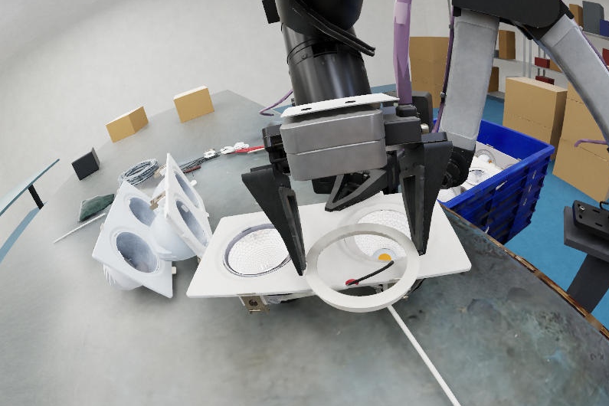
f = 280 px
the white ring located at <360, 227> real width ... 81 millimeters
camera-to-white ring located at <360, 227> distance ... 230 millimeters
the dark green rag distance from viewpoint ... 732 millimeters
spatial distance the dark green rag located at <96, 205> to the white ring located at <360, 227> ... 876 millimeters
